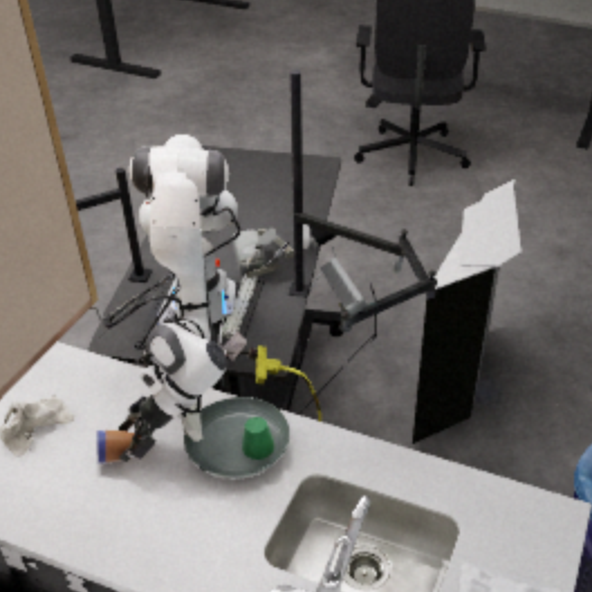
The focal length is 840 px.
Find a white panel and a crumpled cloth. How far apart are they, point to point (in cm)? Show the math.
White panel: pixel (487, 223), depth: about 293.7 cm
Crumpled cloth: pixel (12, 442), depth: about 199.5 cm
Offset across the image: about 144.0 cm
Depth offset = 293.7 - 199.5 = 94.2 cm
Straight-line distance = sqrt(offset across the image^2 + depth offset^2) = sqrt(144.0^2 + 94.2^2) = 172.1 cm
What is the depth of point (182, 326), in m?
1.85
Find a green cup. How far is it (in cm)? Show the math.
Position in the image: (256, 429)
Edge pixels: (257, 417), (257, 459)
Size in the image = 459 - 417 = 42 px
True size: about 10.0 cm
Depth = focal length * true size / size in the image = 840 * 10.0 / 42 = 200.0 cm
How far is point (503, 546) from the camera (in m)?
1.81
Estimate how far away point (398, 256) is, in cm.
231.0
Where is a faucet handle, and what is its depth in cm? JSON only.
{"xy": [328, 588], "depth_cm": 160.9}
